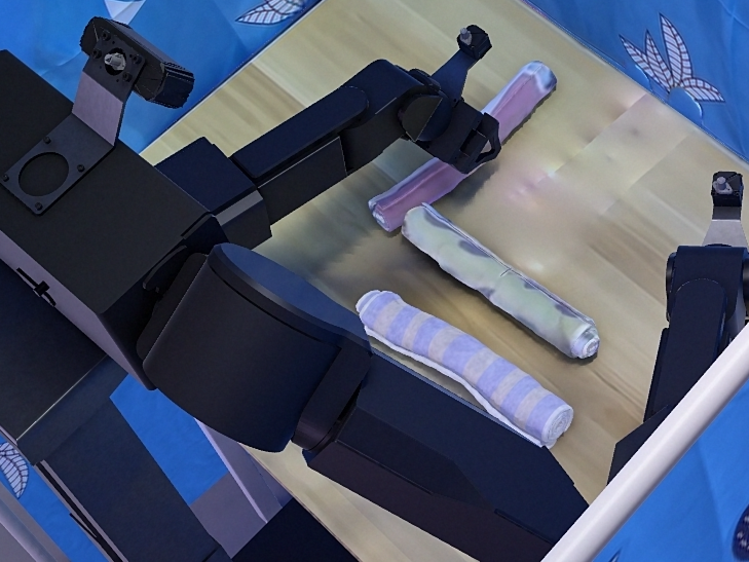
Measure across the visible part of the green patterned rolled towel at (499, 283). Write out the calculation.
Real span ≈ 4.3 cm
Edges: (489, 299), (512, 266)
Span in the image = √((512 - 489)² + (299 - 266)²) = 40 px
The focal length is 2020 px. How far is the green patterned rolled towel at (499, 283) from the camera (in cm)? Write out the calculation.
Depth = focal length · real span / span in the image = 2020 · 4.3 / 40 = 217.2 cm
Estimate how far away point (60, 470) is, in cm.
160.1
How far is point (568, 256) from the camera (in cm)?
214.7
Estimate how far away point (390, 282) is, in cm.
218.3
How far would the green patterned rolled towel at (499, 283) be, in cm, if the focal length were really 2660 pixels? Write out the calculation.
Depth = focal length · real span / span in the image = 2660 · 4.3 / 40 = 285.9 cm
